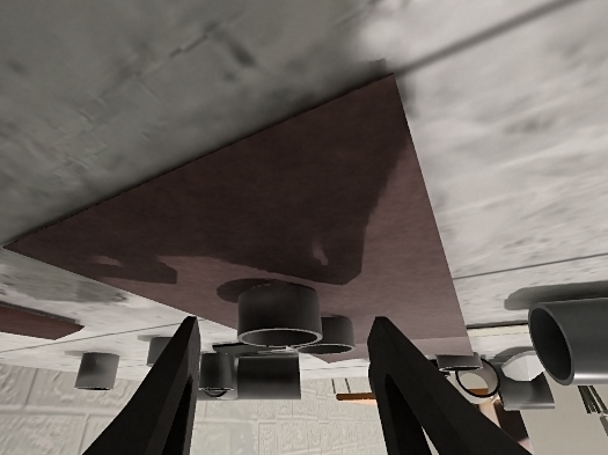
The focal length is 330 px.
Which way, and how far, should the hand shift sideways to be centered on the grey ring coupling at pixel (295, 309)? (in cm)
Right 0.4 cm
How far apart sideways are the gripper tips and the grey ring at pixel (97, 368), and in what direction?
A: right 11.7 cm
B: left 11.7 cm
B: left 11.7 cm
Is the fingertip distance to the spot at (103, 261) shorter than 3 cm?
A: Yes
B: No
B: No
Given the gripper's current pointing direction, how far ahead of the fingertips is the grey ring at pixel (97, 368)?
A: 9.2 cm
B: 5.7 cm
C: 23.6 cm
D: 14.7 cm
B: 5.7 cm
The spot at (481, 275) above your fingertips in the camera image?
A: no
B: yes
B: yes
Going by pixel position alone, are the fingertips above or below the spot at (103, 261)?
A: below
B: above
A: below
